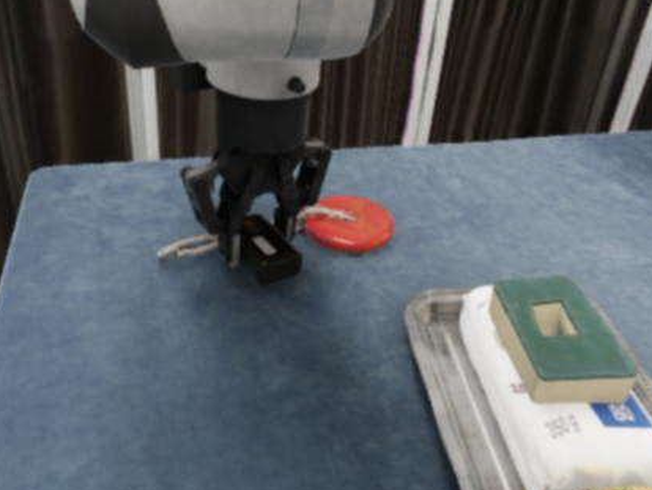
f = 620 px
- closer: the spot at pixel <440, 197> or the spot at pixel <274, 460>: The spot at pixel <274, 460>
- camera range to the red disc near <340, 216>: 65cm
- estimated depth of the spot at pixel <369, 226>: 65cm
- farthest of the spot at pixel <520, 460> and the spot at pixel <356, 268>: The spot at pixel <356, 268>
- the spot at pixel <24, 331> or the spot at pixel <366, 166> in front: The spot at pixel <24, 331>
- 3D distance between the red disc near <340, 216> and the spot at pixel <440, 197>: 15cm
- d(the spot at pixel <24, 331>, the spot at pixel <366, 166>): 44cm
